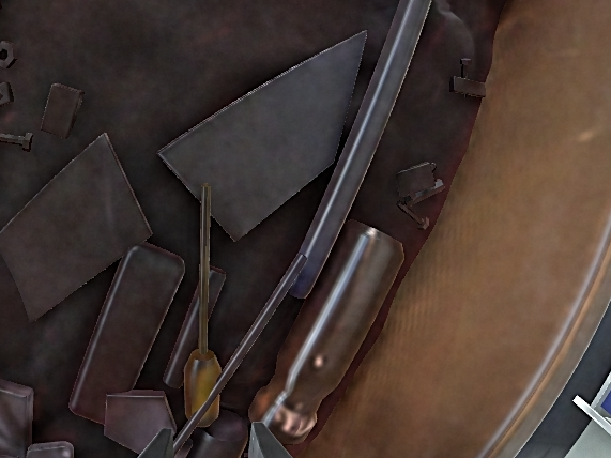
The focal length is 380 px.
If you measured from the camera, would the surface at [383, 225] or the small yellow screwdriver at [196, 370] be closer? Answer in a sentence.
Out of the surface at [383, 225] and the small yellow screwdriver at [196, 370], closest to the camera is the small yellow screwdriver at [196, 370].
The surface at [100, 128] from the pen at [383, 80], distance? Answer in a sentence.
As the crow flies, the surface at [100, 128] to the pen at [383, 80] is 8.5 centimetres.
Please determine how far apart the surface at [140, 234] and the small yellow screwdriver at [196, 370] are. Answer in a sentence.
From the surface at [140, 234] to the small yellow screwdriver at [196, 370] it is 4.7 centimetres.
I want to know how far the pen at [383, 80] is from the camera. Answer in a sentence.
The distance between the lens and the pen at [383, 80] is 10.7 centimetres.
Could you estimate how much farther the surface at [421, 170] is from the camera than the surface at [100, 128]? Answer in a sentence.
With the surface at [100, 128] set to zero depth, the surface at [421, 170] sits at 4.1 centimetres.
